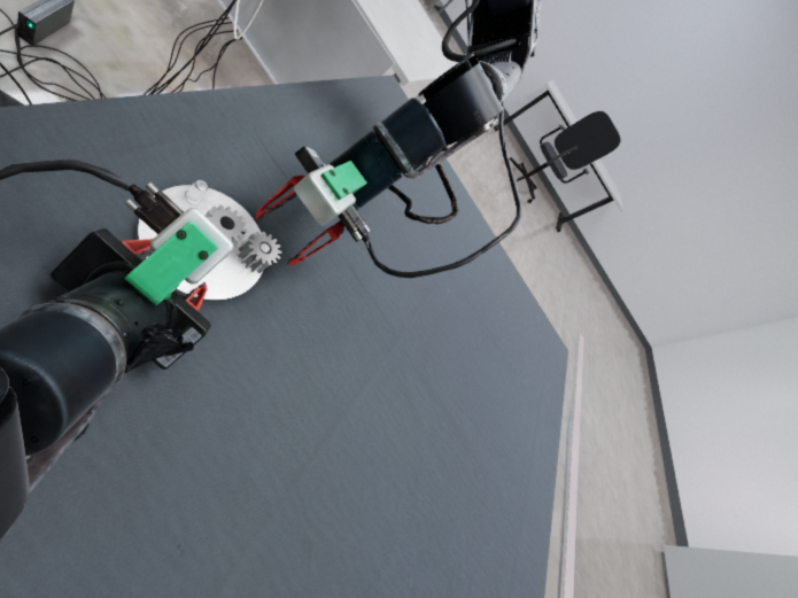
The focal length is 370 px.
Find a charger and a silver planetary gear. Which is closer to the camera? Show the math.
Charger: pixel (44, 21), depth ~ 123.0 cm
Silver planetary gear: pixel (262, 263), depth ~ 40.8 cm
Compare the depths: 40.8 < 123.0
Closer to the camera: silver planetary gear
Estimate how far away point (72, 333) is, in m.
0.189
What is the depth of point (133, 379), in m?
0.314
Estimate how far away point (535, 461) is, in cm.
69.2
